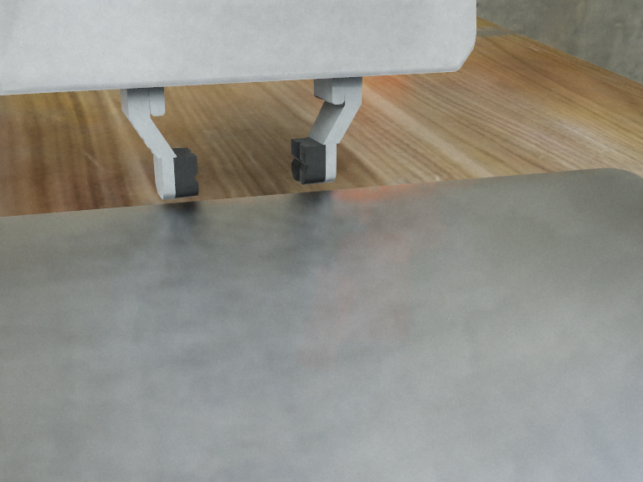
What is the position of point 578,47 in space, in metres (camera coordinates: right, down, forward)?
(0.359, -0.271, 1.016)

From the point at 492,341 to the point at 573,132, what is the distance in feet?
0.899

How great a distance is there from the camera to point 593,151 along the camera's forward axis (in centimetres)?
42.7

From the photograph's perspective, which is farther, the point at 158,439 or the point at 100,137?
the point at 100,137

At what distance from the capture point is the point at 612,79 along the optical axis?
0.563 m

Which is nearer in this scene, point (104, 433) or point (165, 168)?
point (104, 433)

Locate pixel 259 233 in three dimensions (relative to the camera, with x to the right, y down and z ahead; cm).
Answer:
(-2.3, -0.3, 27.5)

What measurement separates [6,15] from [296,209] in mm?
125

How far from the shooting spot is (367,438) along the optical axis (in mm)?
183

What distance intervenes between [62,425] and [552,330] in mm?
146

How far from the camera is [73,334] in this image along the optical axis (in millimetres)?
216

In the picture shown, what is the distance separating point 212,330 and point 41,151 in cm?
21.9

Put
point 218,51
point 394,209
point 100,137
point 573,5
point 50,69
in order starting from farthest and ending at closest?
point 573,5 → point 100,137 → point 394,209 → point 218,51 → point 50,69

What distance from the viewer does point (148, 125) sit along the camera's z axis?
27.8 cm

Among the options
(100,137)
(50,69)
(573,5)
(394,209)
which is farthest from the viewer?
(573,5)

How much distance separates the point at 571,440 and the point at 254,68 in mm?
175

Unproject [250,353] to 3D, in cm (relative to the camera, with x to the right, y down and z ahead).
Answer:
(-2.1, 3.3, 21.1)

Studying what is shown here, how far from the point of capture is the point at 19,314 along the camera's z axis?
223 mm

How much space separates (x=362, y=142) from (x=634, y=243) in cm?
18.2

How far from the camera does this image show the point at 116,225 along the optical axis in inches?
10.84

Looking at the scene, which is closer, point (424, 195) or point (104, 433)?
point (104, 433)

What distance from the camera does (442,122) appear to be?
459 millimetres

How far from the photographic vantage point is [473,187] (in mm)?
320
